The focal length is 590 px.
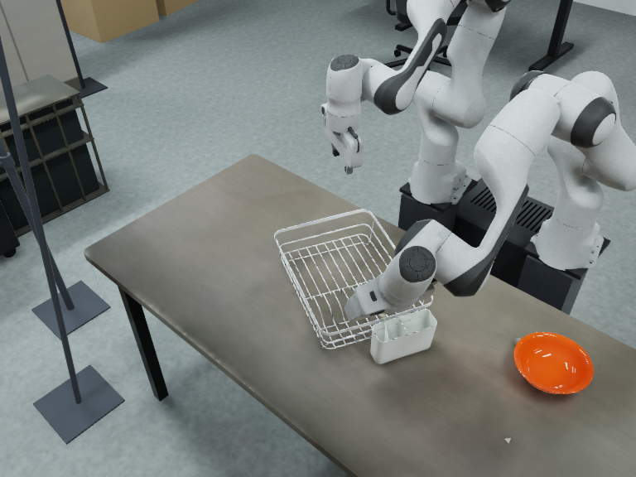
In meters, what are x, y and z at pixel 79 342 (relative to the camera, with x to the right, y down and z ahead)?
(-0.980, 0.426, 2.400)

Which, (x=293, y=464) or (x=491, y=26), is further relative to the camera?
(x=293, y=464)

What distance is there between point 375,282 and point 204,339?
19.72 inches

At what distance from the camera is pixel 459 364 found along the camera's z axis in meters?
1.398

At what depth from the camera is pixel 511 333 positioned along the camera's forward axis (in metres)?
1.469

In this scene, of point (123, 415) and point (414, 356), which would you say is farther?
point (123, 415)

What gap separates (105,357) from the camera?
7.682ft

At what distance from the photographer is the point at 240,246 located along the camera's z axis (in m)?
1.726

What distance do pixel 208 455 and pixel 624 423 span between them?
133.0cm

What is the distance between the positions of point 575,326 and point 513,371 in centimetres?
23.5

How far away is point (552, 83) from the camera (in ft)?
3.871

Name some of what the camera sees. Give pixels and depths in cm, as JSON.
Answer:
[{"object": "orange-red bowl", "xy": [559, 369], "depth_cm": 137.0}, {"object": "white cutlery holder", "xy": [402, 340], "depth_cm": 135.4}]

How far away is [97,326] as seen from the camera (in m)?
2.463

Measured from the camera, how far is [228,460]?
2005 mm

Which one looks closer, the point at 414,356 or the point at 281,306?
the point at 414,356

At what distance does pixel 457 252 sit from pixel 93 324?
1.836 m

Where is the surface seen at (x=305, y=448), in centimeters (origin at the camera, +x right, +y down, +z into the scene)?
(-4.2, 73.1, 203.7)

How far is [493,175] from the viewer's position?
1127mm
